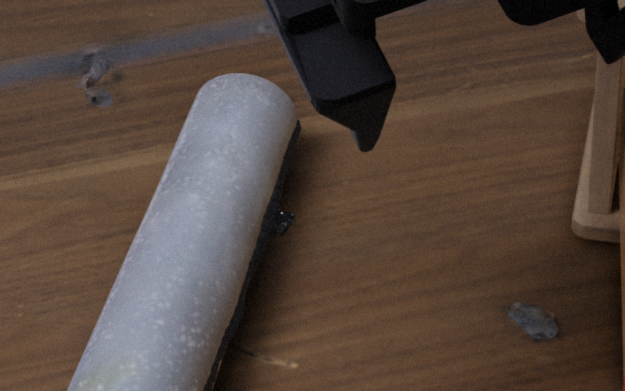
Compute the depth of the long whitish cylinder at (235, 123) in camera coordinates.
Estimated at 525 mm.
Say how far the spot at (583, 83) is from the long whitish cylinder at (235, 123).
About 166 mm apart.
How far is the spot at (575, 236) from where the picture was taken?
The camera is 527 mm from the spot at (575, 236).
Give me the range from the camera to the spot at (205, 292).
Estimated at 469 mm.
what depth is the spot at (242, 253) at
I'd estimate 491 mm.
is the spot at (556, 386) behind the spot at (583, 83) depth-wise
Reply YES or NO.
NO
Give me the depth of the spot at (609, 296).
It's about 502 mm away.
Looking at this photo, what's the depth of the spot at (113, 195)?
It's 569 mm away.
